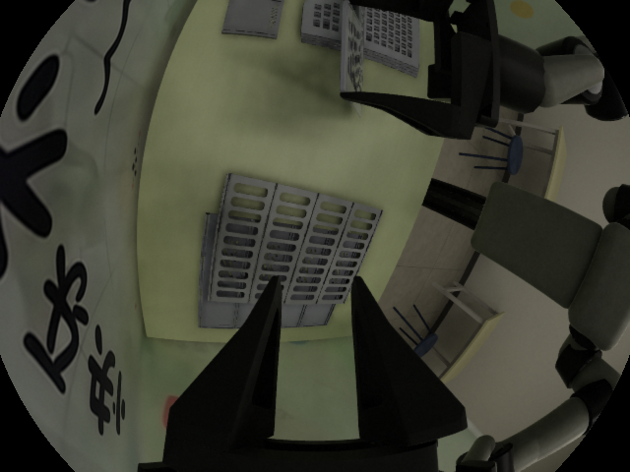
The grey slotted panel near <301, 247> has a depth from the camera of seventeen inches.
Looking at the spot at <229, 206> and the spot at <463, 88>, the camera sits closer to the spot at <463, 88>.
The depth of the spot at <325, 17> is eleven inches.
Measured from the camera, the closer of the spot at <358, 237> and the spot at <409, 257> is the spot at <358, 237>.
From where the picture was taken, the spot at <365, 289> is about four inches away.
Going straight from the spot at <358, 237> to the grey slotted panel near <301, 247> covers five inches.
The distance between the camera and the spot at <211, 140> comes out to twelve inches.
